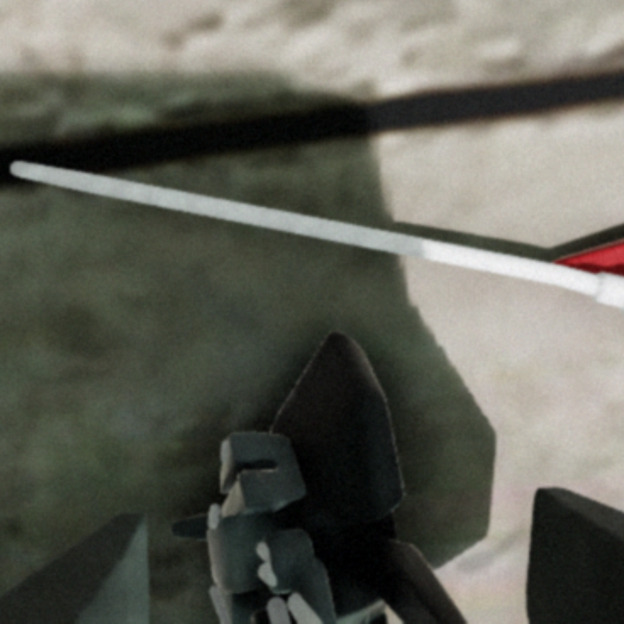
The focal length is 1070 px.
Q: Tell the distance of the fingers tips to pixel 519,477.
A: 2.3 cm
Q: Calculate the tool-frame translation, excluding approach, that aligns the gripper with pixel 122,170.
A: 2.2 cm left, then 3.8 cm up
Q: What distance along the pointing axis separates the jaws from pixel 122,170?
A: 0.9 cm
